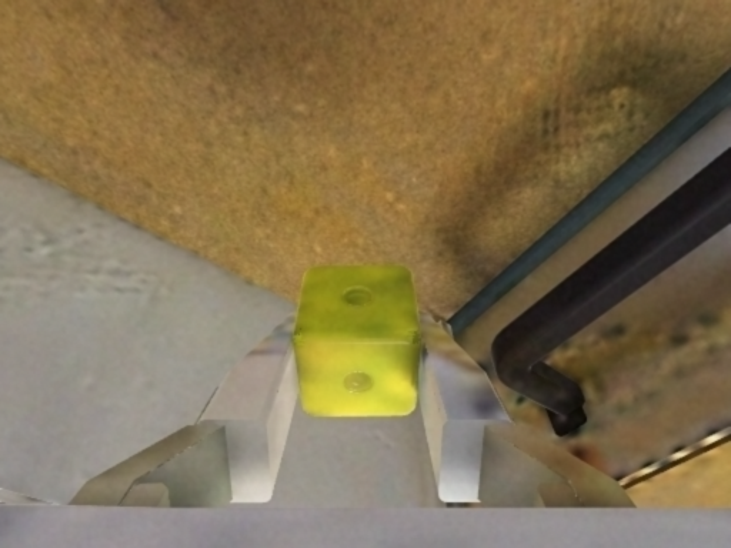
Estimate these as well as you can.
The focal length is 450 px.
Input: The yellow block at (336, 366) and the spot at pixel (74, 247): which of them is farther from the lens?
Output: The spot at pixel (74, 247)
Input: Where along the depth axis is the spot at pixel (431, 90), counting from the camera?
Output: 33.2 cm
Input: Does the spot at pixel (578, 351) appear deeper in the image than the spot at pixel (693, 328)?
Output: Yes
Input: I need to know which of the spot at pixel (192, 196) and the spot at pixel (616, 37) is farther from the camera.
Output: The spot at pixel (192, 196)
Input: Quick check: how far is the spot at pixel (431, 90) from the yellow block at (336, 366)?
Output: 27.0 cm
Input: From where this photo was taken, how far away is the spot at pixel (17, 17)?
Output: 30.3 cm
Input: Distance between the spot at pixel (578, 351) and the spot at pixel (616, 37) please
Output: 22.6 cm
